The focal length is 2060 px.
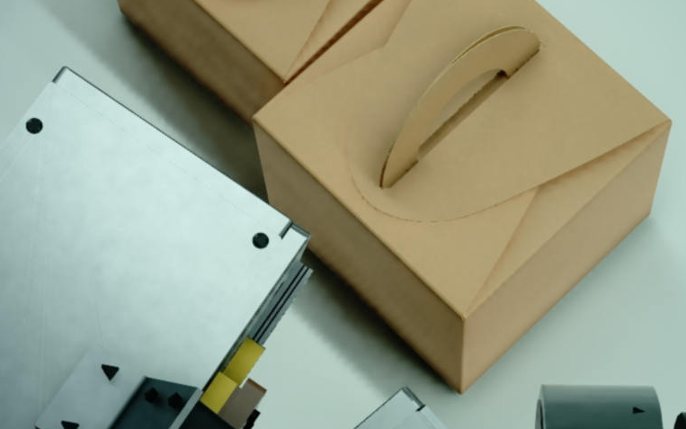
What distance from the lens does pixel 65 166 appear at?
0.556 m

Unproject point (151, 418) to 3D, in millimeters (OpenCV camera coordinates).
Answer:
(-48, 52, 522)

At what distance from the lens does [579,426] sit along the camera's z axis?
0.282 meters

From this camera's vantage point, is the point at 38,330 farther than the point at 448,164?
No

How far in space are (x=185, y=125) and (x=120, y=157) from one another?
187 millimetres

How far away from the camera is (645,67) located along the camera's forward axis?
0.744m

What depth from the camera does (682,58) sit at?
745 millimetres

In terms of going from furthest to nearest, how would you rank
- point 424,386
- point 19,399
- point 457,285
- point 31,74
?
point 31,74 > point 424,386 > point 457,285 > point 19,399

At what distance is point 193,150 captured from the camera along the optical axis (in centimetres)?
74.1

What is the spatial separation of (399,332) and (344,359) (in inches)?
0.84

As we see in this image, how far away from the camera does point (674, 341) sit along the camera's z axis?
2.320 feet

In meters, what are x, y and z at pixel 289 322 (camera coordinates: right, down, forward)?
(-0.019, 0.038, 0.716)

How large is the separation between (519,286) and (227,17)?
5.06 inches

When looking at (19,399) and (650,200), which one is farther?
(650,200)

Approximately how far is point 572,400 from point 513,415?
0.415m

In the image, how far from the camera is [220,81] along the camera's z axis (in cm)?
72.5

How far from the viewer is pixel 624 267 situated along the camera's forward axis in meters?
0.718
